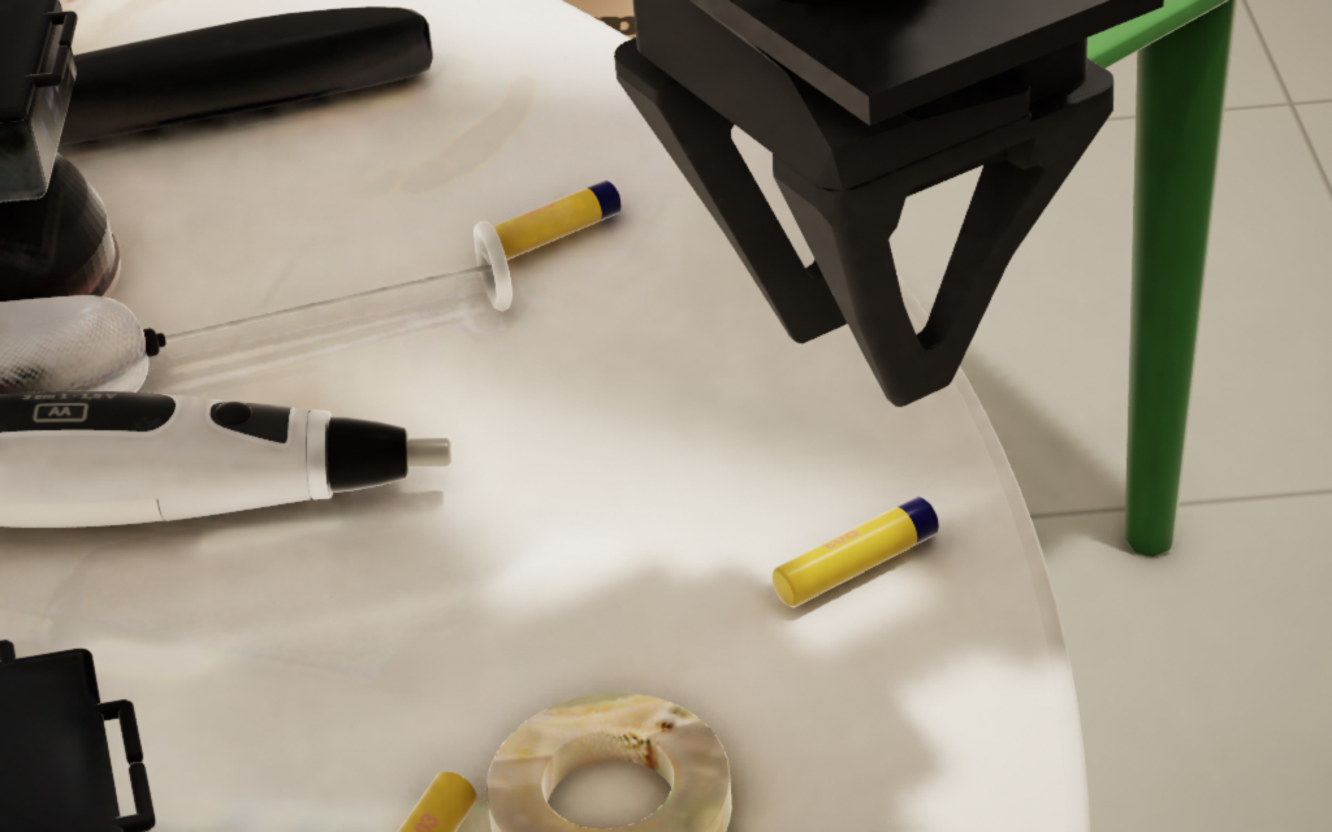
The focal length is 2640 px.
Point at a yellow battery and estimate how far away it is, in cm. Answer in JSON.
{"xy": [865, 549], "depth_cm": 59.1}
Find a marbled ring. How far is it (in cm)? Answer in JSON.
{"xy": [622, 723], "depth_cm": 55.2}
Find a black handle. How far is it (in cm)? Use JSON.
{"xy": [194, 90], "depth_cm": 75.1}
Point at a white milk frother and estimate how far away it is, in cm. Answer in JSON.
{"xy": [68, 326], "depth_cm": 64.2}
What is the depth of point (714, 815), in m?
0.53
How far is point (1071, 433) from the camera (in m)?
1.75
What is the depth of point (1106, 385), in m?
1.79
